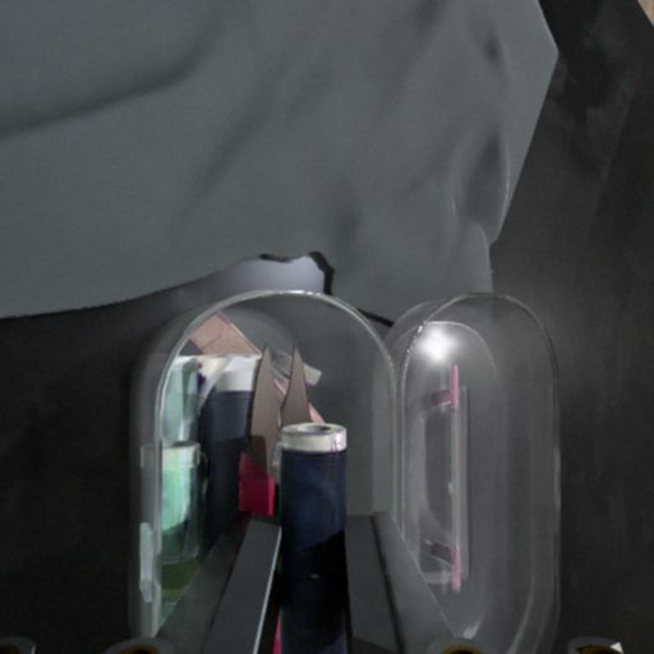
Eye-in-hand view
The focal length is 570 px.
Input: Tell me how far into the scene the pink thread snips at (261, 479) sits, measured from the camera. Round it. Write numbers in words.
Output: Sixteen centimetres
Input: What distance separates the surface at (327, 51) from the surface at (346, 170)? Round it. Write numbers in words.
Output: Four centimetres
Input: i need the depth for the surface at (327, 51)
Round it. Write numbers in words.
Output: Twenty centimetres
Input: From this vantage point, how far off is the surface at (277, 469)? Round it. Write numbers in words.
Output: Seventeen centimetres
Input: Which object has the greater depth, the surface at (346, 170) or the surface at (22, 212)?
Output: The surface at (346, 170)
